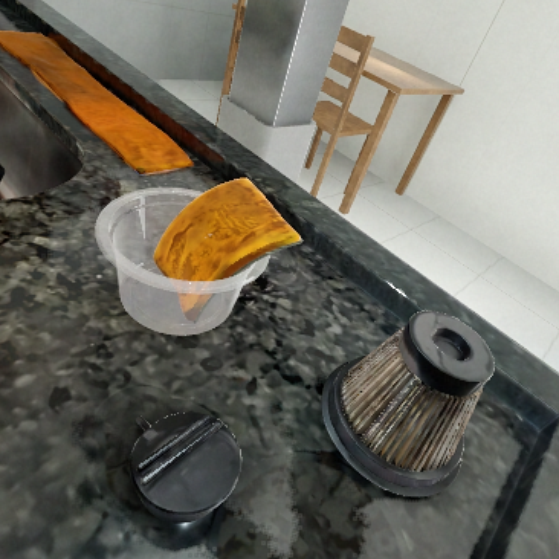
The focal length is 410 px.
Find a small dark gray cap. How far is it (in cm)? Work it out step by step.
Position in the image: (193, 484)
Opposite edges: (129, 468), (241, 468)
Span in the image = 241 - 129 = 112 px
True span ≈ 5.0 cm
Depth = focal length × true span / span in the image = 410 × 5.0 / 112 = 18.3 cm
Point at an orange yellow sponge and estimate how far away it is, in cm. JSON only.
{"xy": [226, 232], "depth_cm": 26.8}
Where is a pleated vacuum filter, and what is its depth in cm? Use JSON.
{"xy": [434, 379], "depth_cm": 20.9}
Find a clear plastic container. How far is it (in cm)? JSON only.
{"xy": [116, 239], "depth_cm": 26.7}
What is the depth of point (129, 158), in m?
0.42
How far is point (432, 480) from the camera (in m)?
0.23
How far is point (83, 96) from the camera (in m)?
0.50
